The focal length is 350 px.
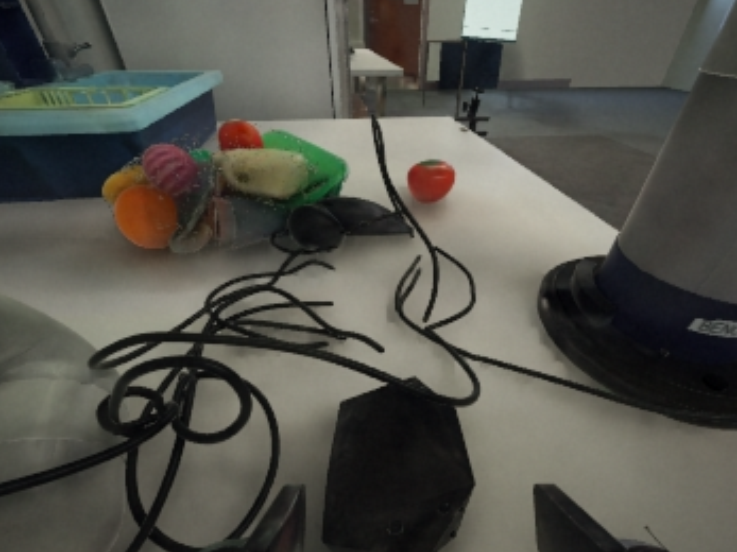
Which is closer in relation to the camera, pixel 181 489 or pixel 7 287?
pixel 181 489

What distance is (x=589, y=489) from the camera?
0.162 metres

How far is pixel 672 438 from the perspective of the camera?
0.180 meters

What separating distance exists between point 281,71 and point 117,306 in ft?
2.425

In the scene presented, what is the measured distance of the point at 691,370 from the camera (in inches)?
7.64

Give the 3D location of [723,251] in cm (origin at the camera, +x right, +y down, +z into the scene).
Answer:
(18.1, -1.3, 16.6)

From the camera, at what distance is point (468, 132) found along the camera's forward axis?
724 millimetres

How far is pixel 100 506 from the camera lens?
0.131 meters

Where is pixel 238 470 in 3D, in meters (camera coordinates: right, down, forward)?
(-0.064, 0.098, 0.177)

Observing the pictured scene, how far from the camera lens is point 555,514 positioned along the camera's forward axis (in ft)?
0.306

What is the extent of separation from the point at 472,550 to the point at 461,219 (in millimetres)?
320

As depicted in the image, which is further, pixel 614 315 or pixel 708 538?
pixel 614 315

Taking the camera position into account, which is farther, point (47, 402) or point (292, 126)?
point (292, 126)

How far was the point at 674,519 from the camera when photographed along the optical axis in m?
0.150

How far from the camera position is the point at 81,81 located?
591 millimetres

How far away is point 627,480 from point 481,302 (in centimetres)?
14.4

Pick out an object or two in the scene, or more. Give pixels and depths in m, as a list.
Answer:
- toy aubergine (326, 226): 0.318 m
- red tomato (440, 181): 0.406 m
- small black box (406, 470): 0.133 m
- toy dish rack (32, 98): 0.490 m

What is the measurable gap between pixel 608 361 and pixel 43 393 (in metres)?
0.288
